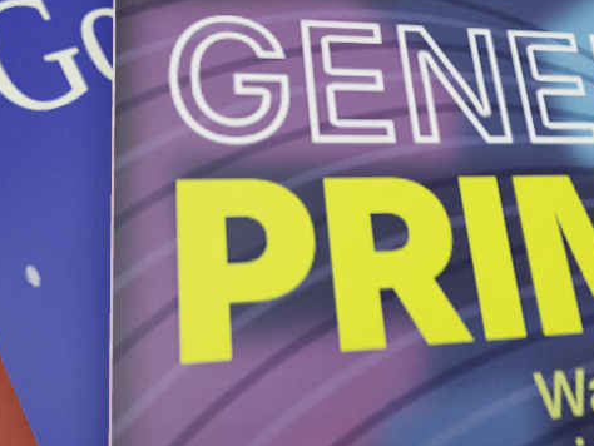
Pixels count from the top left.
> Tell me the distance from the viewpoint to the spot at pixel 508,318. In cm, please. Tell me briefly.
10.7 cm.
> Out of the spot at pixel 544,425 and the spot at pixel 422,74, which one is the farther away? Tell me briefly.
That would be the spot at pixel 422,74.
> Quick one: depth of the spot at pixel 389,416? In cm, please. Tell me briefly.
Estimated at 9.8 cm.
> the camera and the spot at pixel 360,15 more than 20 cm apart? Yes or no?
no
> Tell me the distance from the viewpoint to the spot at pixel 193,115. In cm, please. Tell me briefly.
Close to 11.1 cm.
> Tell me the distance from the viewpoint to the spot at pixel 281,24. In cm, please. Tell me briefly.
Roughly 12.1 cm from the viewpoint.
> The spot at pixel 422,74 from the spot at pixel 193,115, distance? In cm, please. Tell me briefly.
My estimate is 3.9 cm.
